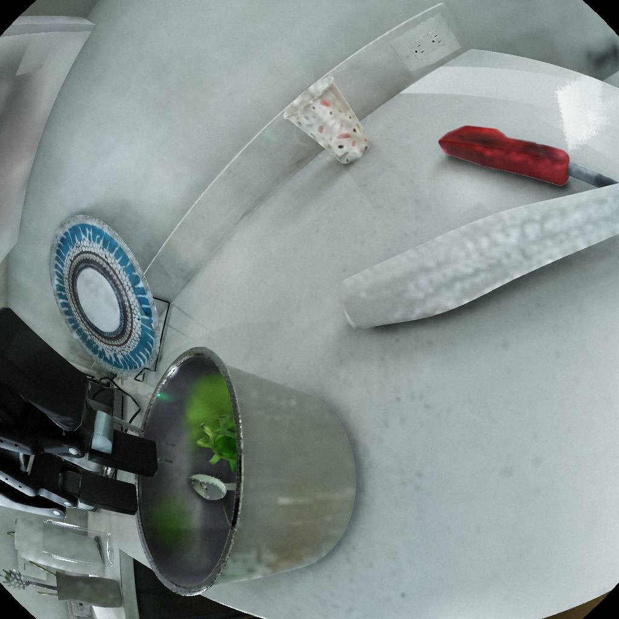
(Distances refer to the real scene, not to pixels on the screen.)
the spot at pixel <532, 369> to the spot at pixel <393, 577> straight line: 157 millimeters
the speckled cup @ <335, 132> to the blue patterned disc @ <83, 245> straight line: 585 millimeters
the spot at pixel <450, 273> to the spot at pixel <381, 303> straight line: 52 millimeters
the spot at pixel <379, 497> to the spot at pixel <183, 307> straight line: 567 millimeters
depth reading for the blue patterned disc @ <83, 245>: 498 millimeters
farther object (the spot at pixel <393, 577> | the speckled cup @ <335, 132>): the speckled cup @ <335, 132>
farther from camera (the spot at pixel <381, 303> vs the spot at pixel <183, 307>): the spot at pixel <183, 307>
